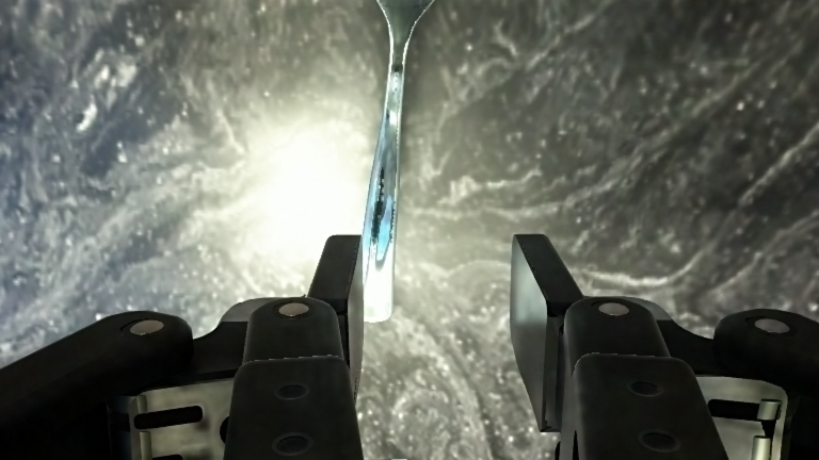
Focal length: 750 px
### Relative to the hand, does the silver fork fall on the left or right?
left

### Camera view: the point at (214,275) left or right of the gripper?
left

### Looking down from my wrist, is the point at (518,179) off to my left?
No.

### How much left-right adjustment before the fingers are lined up with the point at (212,263)? In m, please.
0.080 to the left

### How far in front of the tool tip does the point at (214,275) sit along the gripper's axis, ignoring sideways offset? In m, please.
0.132

### I want to know how far the silver fork is from the camera. In m, please.
0.290

